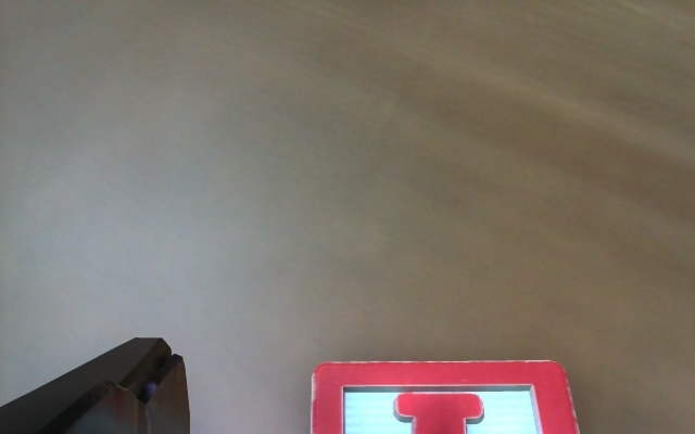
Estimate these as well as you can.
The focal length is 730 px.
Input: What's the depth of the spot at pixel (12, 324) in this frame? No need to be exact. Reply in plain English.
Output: The spot at pixel (12, 324) sits 0.12 metres from the camera.
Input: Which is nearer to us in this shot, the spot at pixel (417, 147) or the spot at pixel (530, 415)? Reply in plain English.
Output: Comparing the spot at pixel (417, 147) and the spot at pixel (530, 415), the smaller distance from the camera belongs to the spot at pixel (530, 415).
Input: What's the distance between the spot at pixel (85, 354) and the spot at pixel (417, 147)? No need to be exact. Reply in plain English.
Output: A string stretched from the spot at pixel (85, 354) to the spot at pixel (417, 147) would measure 0.08 metres.
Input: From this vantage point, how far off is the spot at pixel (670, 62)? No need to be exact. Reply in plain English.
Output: The range from the camera to the spot at pixel (670, 62) is 0.17 metres.
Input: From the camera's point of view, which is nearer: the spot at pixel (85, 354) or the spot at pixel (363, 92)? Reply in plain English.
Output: Checking the spot at pixel (85, 354) against the spot at pixel (363, 92), the one with less depth is the spot at pixel (85, 354).
